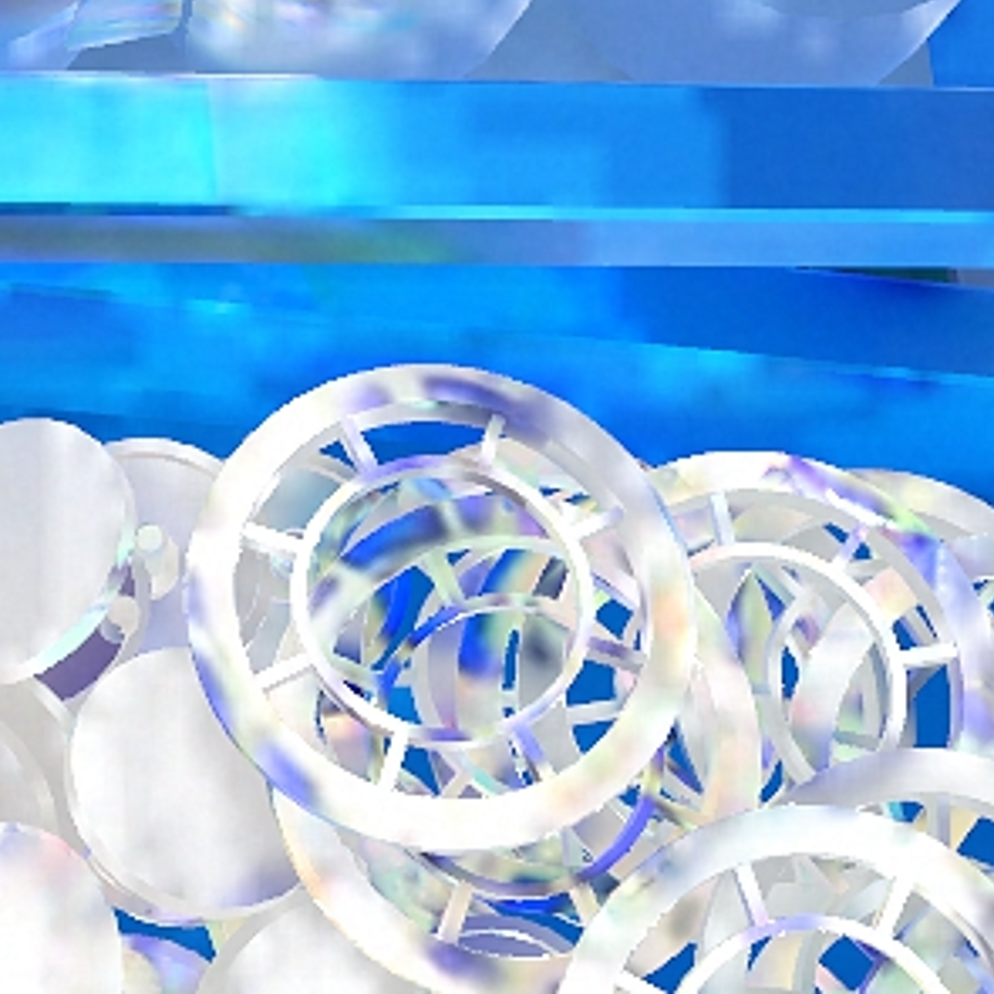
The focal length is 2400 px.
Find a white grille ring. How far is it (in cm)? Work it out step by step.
Pixel: (213, 604)
Edges: (185, 609), (696, 609)
Span in the image = 696 - 185 = 511 px
True span ~ 5.9 cm
Distance = focal length * true span / span in the image = 2400 * 5.9 / 511 = 27.7 cm
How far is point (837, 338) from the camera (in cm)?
30.6
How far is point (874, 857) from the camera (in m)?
0.266
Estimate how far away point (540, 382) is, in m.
0.308
